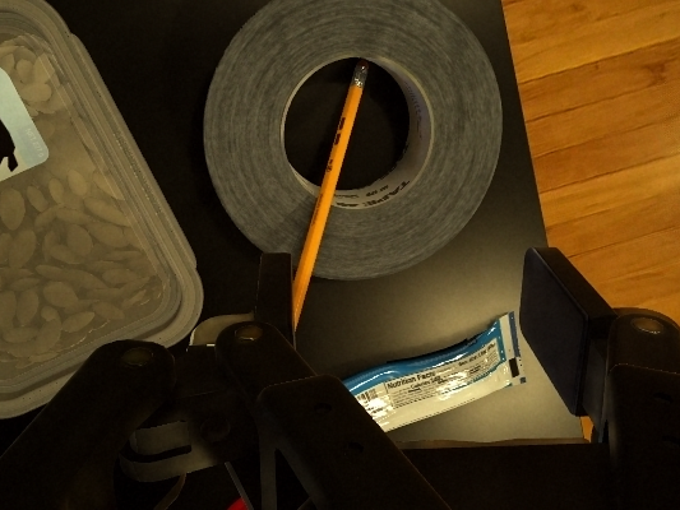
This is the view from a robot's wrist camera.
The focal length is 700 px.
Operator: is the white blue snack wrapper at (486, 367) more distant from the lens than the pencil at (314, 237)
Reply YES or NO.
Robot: YES
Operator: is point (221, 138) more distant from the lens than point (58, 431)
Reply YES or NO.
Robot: YES
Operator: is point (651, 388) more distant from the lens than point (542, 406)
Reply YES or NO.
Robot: NO
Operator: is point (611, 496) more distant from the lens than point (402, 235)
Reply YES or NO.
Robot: NO
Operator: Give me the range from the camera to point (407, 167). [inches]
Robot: 15.4 inches
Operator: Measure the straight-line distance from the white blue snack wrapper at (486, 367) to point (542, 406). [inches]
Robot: 2.4 inches
